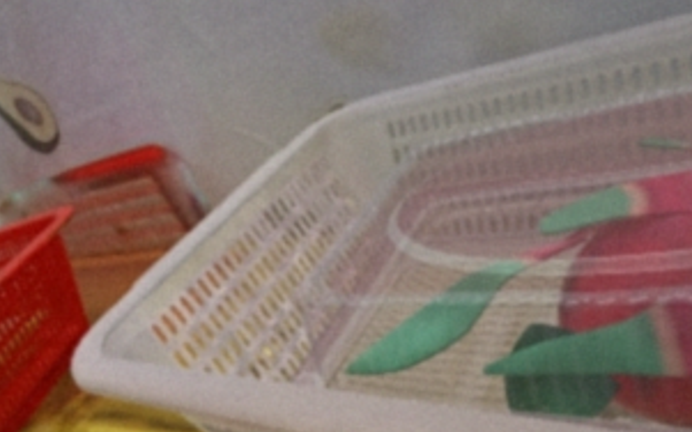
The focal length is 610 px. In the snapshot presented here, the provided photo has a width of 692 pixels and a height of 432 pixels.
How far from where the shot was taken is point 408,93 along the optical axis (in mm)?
365

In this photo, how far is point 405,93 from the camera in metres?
0.367

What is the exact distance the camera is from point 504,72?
33.5cm

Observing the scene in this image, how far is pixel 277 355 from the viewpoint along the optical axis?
30.2cm

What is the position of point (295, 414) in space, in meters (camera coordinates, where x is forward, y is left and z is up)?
(0.154, 0.014, -0.052)

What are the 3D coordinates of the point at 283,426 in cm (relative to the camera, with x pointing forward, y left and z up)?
(15.2, 1.7, -5.4)

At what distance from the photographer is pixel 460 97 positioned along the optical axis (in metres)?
0.350

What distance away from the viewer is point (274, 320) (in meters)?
0.308

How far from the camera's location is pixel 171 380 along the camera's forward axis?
18.8cm

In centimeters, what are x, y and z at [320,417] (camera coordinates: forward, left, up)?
(15.0, 0.7, -5.1)

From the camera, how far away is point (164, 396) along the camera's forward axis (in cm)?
18.1

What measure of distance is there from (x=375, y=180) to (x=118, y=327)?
0.646ft

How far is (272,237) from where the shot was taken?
32.3cm

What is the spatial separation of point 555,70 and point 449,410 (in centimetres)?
22.8
